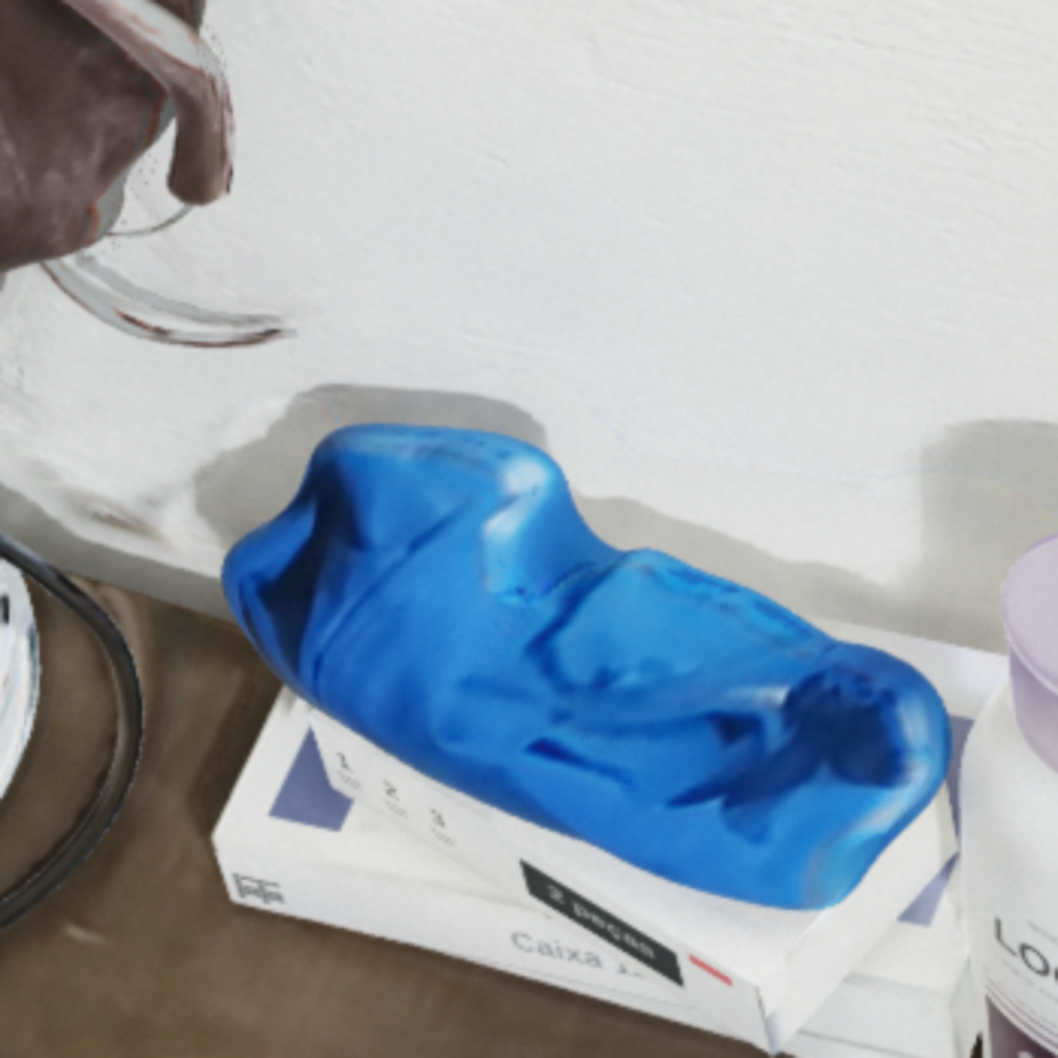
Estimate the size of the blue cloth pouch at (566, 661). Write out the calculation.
Actual size: about 15.8 cm
Edge pixels: (292, 501), (885, 847)
Size in pixels = sqrt((885 - 292)^2 + (847 - 501)^2) = 687 px
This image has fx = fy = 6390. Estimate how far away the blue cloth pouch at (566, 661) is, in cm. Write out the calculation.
Depth = focal length * actual size / size in pixels = 6390 * 15.8 / 687 = 147.0 cm
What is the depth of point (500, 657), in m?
1.396
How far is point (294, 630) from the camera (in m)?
1.405
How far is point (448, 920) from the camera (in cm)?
143.9
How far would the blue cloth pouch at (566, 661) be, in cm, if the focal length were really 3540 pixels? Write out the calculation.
Depth = focal length * actual size / size in pixels = 3540 * 15.8 / 687 = 81.4 cm
